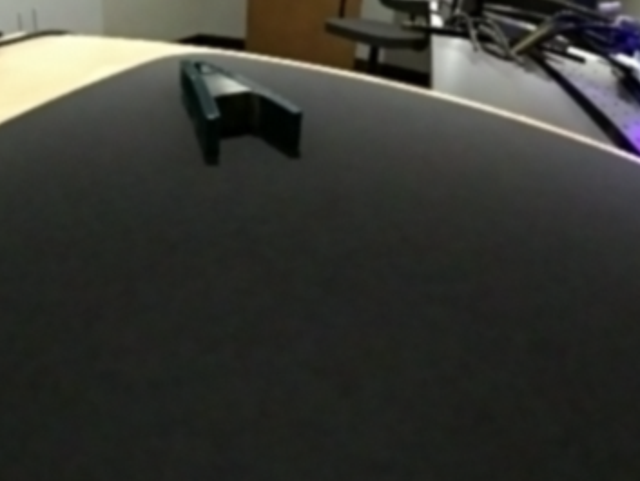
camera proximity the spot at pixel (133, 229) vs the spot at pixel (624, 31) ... the spot at pixel (133, 229)
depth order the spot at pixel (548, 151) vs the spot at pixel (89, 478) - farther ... the spot at pixel (548, 151)
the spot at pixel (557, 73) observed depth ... 38.2 cm
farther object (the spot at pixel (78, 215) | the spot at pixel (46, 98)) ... the spot at pixel (46, 98)
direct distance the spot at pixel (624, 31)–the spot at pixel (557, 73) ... 9.3 cm
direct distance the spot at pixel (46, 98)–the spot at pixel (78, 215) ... 9.2 cm
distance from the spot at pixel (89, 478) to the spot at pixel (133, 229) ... 4.6 cm
